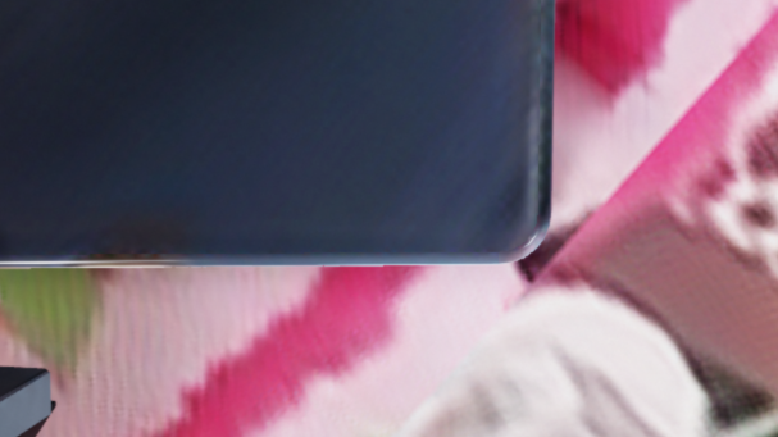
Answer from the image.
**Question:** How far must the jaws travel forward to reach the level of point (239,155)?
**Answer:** 0.006 m in the pointing direction.

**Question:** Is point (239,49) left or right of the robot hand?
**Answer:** Right, I think.

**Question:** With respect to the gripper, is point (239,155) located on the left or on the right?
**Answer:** right

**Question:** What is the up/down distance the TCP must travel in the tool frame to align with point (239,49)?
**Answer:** Estimate: 0.005 m down.

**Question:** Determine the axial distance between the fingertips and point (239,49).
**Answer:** Approximately 0.006 m.

